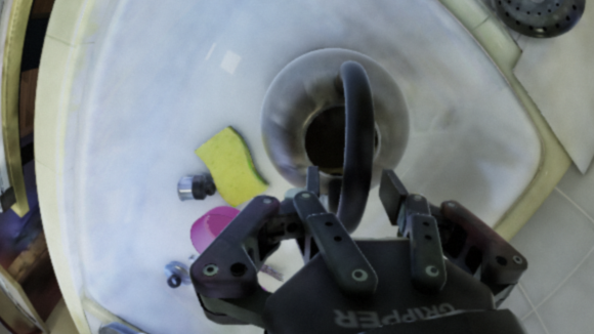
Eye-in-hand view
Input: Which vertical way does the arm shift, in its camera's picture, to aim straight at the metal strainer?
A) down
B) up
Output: B
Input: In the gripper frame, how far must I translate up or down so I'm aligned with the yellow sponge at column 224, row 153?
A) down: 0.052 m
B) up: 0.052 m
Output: A
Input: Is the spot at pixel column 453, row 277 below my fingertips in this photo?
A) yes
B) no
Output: A
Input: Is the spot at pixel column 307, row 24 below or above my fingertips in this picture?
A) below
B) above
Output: B
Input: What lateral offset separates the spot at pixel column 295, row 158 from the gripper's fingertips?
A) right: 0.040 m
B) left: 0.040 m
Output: B
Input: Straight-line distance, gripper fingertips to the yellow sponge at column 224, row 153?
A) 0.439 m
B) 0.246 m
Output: B
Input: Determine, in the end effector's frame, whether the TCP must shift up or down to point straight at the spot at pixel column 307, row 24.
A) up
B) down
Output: A
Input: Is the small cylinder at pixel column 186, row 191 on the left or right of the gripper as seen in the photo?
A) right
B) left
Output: B
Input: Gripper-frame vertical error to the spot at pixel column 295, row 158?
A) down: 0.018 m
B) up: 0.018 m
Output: A
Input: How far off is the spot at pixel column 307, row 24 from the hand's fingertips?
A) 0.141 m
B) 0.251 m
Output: B
